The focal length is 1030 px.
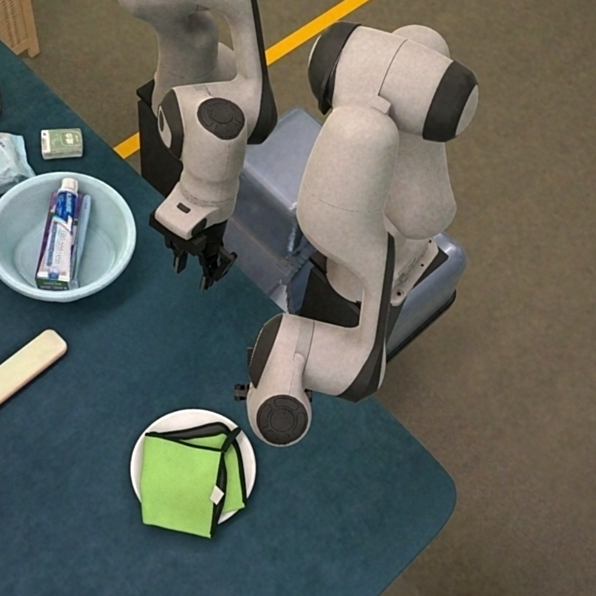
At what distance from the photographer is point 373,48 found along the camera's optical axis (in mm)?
1256

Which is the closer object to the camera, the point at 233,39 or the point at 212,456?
the point at 233,39

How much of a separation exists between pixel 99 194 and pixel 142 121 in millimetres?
295

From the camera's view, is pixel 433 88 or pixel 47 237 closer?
pixel 433 88

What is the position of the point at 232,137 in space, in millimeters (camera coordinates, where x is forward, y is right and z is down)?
(1437, -91, -225)

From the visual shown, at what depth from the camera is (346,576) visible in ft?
5.40

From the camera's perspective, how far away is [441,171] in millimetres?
1534

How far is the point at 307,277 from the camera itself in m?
2.16

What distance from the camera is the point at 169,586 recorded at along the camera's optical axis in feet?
5.28

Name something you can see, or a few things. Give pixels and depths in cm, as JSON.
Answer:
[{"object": "green folded cloth", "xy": [175, 469], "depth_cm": 166.7}, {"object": "light blue toothbrush", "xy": [79, 248], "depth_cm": 183.4}]

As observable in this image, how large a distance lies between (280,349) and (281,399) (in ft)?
0.23

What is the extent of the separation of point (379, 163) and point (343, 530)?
705 mm

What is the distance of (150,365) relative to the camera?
1782 millimetres

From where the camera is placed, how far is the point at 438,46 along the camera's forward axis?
4.424 ft

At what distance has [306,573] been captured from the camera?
5.388ft

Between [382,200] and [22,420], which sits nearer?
[382,200]

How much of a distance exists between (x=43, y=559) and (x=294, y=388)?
546mm

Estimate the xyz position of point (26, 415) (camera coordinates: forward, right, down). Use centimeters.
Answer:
(171.6, -45.4, 19.7)
